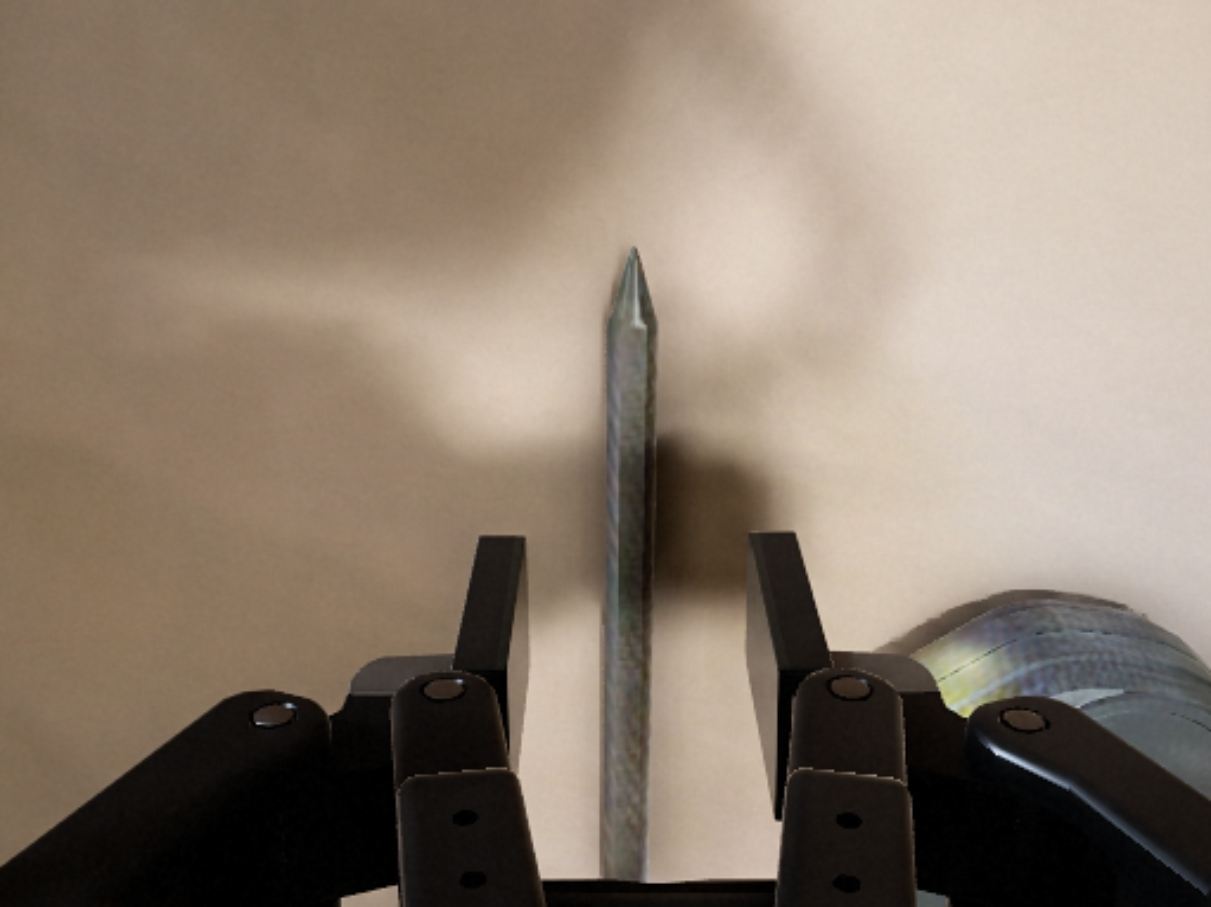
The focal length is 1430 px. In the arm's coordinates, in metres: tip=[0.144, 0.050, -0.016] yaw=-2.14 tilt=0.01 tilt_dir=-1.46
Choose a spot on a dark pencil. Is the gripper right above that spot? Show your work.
Dark pencil: at (633, 543)
Where the gripper would land: (630, 500)
Error right in the image ≈ 0.000 m
Error up in the image ≈ -0.008 m
Image right, in the arm's axes = (cos(yaw), sin(yaw)) = (cos(-2.14), sin(-2.14)) = (-0.539, -0.842)
Image up, in the arm's axes = (-sin(yaw), cos(yaw)) = (0.842, -0.539)
Move = error right × image right + error up × image up = 0.000 × (-0.539, -0.842) + (-0.008) × (0.842, -0.539) = (-0.007, 0.004) m
New position = tip + move = (0.144, 0.050) + (-0.007, 0.004) = (0.137, 0.054) m
Distance to move = √((-0.007)² + 0.004²) = 0.008 m
Lined up (within 0.02 m)? 0.008 < 0.02, so yes
